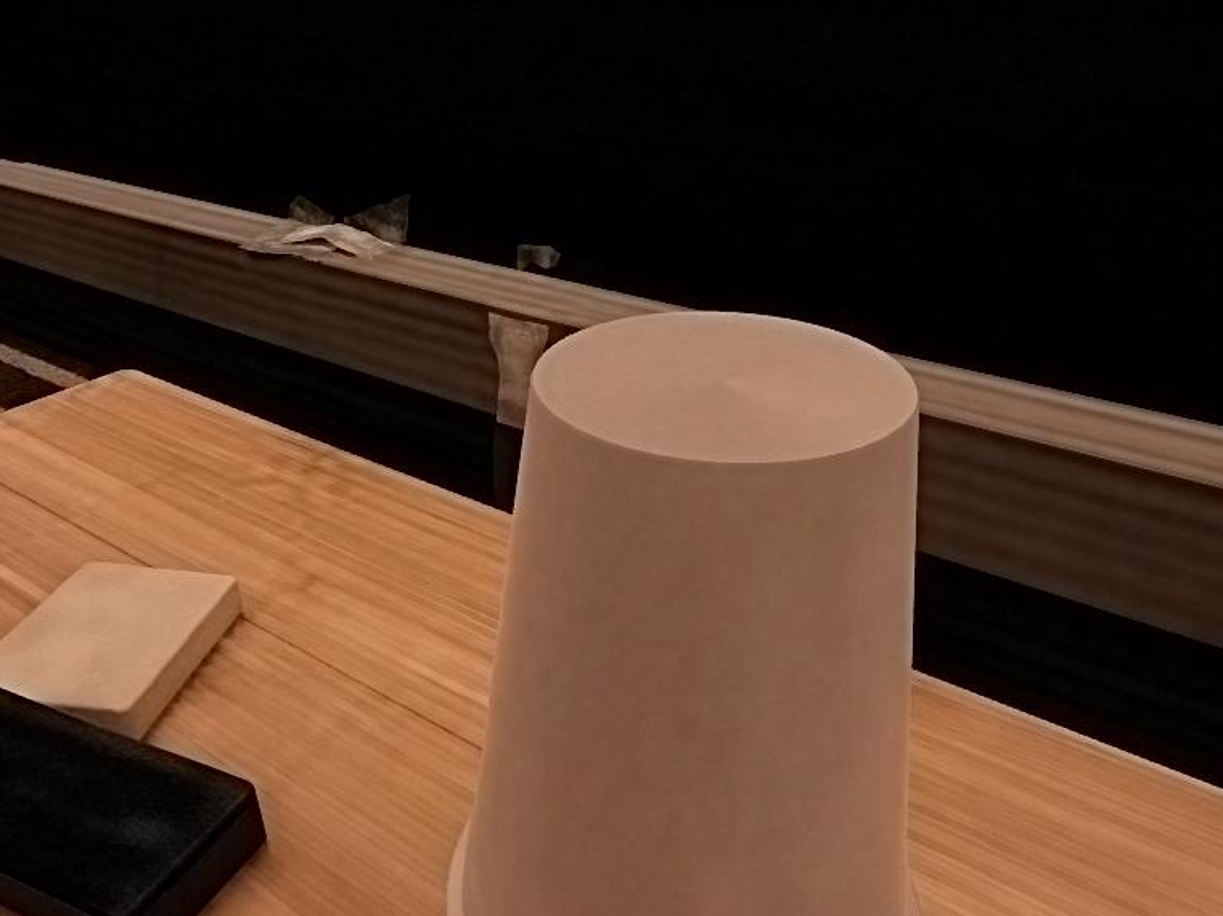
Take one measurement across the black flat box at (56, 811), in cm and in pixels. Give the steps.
Actual size: about 6.6 cm
Endpoints: (9, 909), (99, 725)
Apparent size = sqrt((99 - 9)^2 + (909 - 725)^2) = 205 px
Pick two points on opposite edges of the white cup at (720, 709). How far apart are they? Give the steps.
Actual size: about 7.4 cm
Endpoints: (487, 709), (911, 709)
Apparent size = 911 - 487 = 424 px
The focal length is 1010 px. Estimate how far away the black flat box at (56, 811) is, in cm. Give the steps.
Depth = focal length * actual size / apparent size = 1010 * 6.6 / 205 = 32.5 cm
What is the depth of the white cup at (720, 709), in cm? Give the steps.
Depth = focal length * actual size / apparent size = 1010 * 7.4 / 424 = 17.6 cm
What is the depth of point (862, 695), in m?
0.16
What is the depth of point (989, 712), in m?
0.40
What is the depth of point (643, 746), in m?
0.16
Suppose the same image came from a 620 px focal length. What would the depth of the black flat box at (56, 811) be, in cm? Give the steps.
Depth = focal length * actual size / apparent size = 620 * 6.6 / 205 = 20.0 cm
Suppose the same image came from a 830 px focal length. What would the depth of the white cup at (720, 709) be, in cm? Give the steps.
Depth = focal length * actual size / apparent size = 830 * 7.4 / 424 = 14.5 cm
